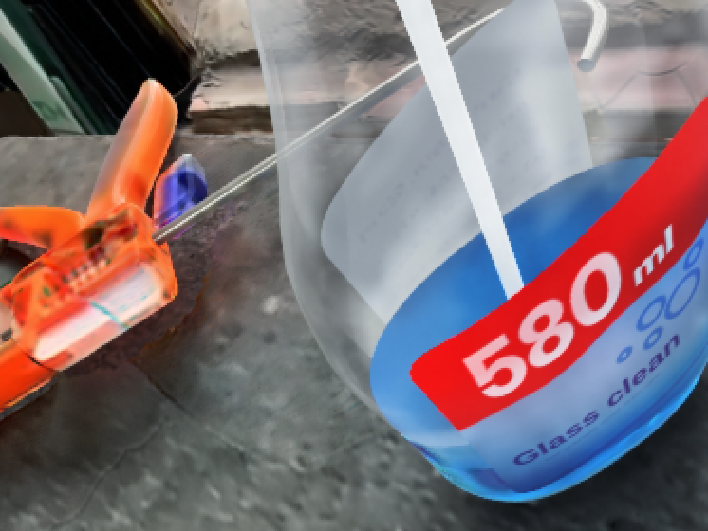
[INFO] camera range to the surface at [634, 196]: 108 mm
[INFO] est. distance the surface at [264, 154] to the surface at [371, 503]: 174 mm
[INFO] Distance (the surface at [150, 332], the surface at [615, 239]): 235 mm
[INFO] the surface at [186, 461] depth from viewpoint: 264 mm
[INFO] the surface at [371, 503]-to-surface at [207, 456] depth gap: 34 mm
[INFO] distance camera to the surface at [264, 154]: 334 mm
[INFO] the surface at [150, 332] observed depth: 306 mm
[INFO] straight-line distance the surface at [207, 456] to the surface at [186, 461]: 9 mm
